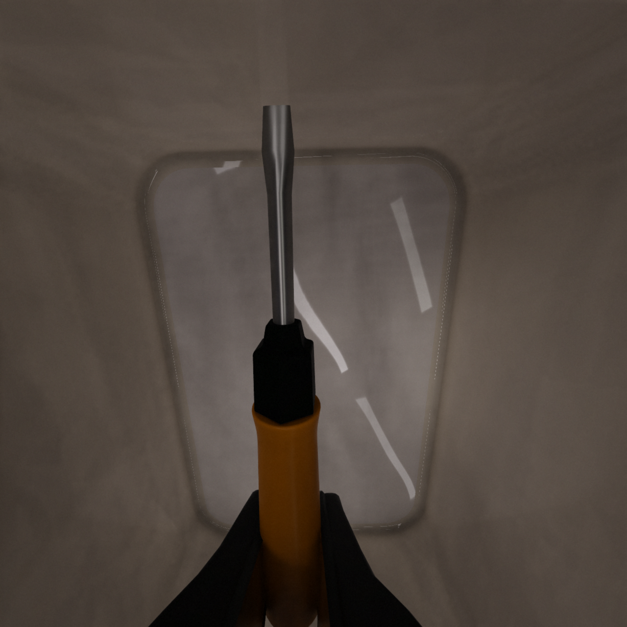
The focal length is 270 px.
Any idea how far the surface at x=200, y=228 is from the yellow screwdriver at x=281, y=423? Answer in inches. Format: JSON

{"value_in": 5.5}

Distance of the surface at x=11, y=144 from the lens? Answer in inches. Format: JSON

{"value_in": 3.4}

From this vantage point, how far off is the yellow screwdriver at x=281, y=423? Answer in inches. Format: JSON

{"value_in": 2.2}

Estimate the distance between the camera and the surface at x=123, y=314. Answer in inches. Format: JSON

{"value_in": 5.6}

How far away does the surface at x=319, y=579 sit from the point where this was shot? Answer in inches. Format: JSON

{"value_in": 2.9}

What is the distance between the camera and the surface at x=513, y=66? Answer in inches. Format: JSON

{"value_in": 3.0}

